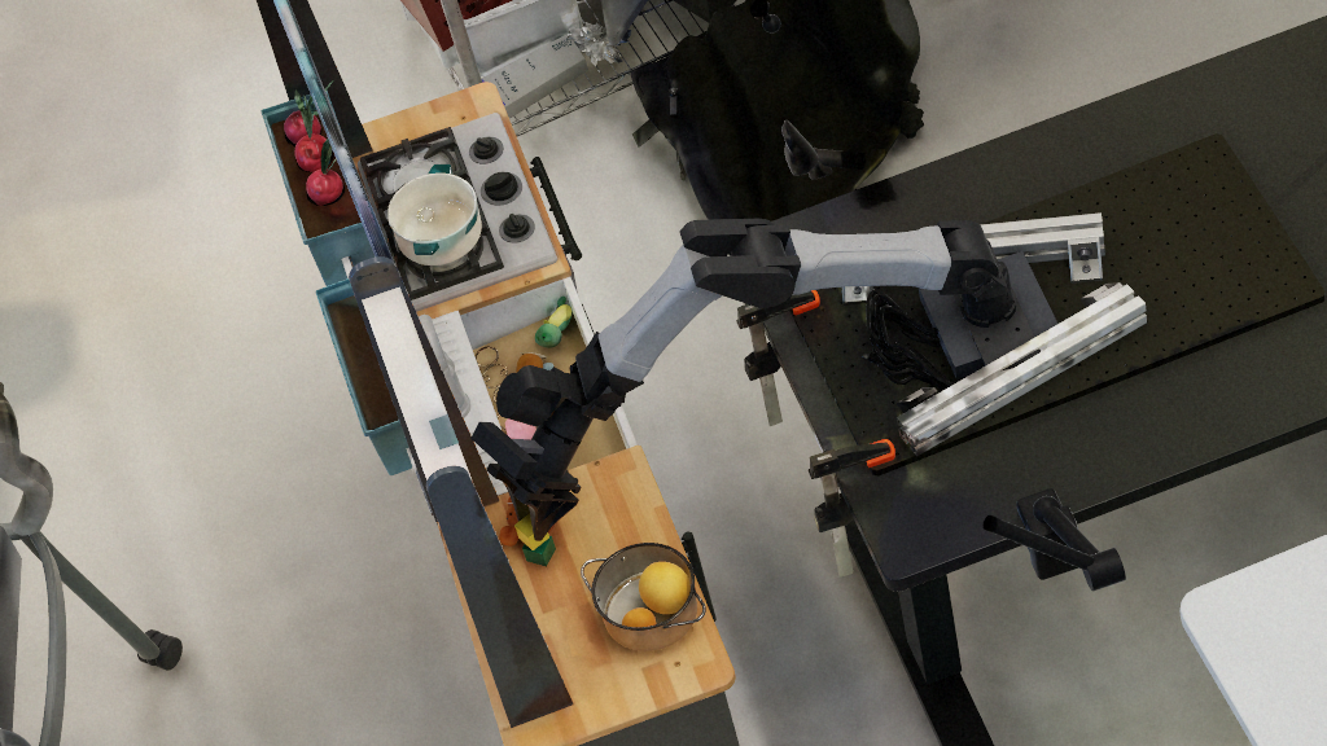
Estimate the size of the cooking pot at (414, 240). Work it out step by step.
Physical size ~ 12.6 cm
Opposite edges: (398, 243), (475, 193)
Apparent size = sqrt((475 - 398)**2 + (243 - 193)**2) = 92 px
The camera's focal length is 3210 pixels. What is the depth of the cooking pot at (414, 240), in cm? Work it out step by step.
Distance from the camera = focal length * physical size / apparent size = 3210 * 12.6 / 92 = 439.6 cm
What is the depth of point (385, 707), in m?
4.704
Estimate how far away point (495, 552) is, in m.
3.694
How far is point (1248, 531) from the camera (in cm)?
464.3
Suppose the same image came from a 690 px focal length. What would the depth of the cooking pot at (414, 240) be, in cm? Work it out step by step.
Distance from the camera = focal length * physical size / apparent size = 690 * 12.6 / 92 = 94.5 cm
